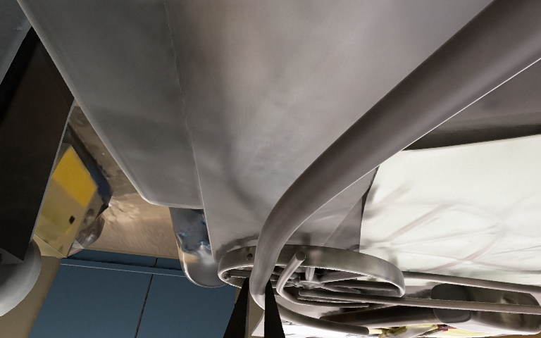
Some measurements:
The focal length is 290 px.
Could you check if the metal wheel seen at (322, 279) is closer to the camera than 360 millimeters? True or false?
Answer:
True.
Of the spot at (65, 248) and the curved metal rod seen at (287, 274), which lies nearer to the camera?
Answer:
The curved metal rod seen at (287, 274) is the nearer one.
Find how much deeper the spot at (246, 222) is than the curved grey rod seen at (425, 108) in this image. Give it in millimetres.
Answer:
About 163 millimeters further away.
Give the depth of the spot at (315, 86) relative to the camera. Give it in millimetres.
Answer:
The camera is 94 millimeters from the spot at (315, 86).
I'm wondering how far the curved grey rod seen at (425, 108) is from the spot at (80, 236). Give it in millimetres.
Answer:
It's about 1885 millimeters.
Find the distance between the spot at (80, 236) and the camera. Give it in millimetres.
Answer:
Approximately 1562 millimeters.
